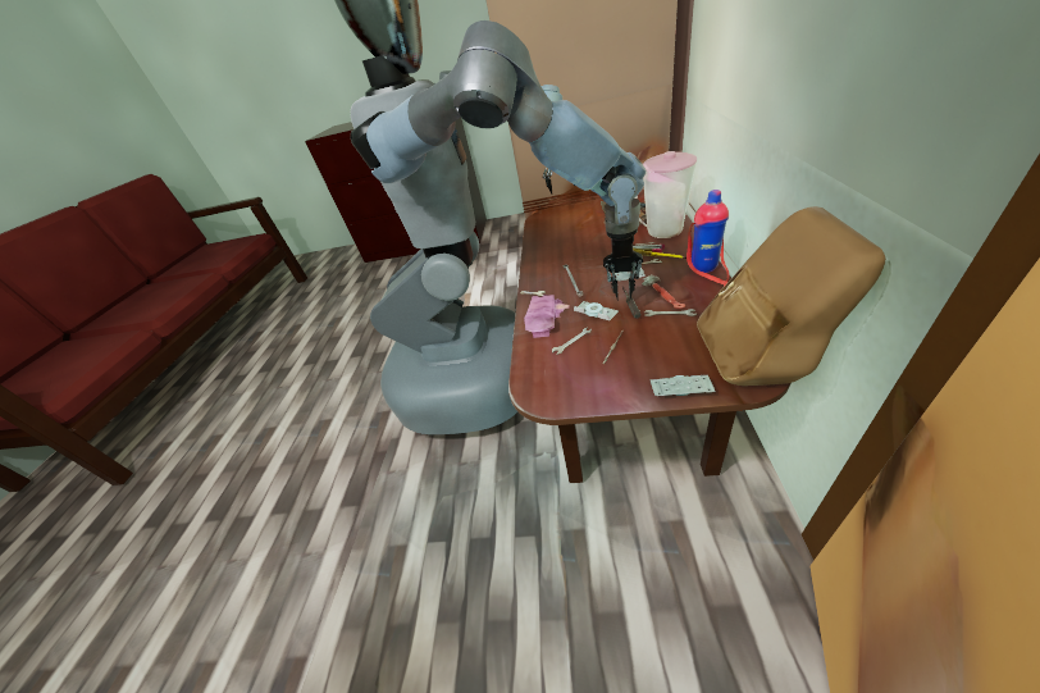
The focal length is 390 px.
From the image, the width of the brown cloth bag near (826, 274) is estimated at 9.2 in.
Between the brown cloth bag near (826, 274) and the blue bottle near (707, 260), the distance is 18.2 in.
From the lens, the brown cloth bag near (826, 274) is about 25.5 in away.
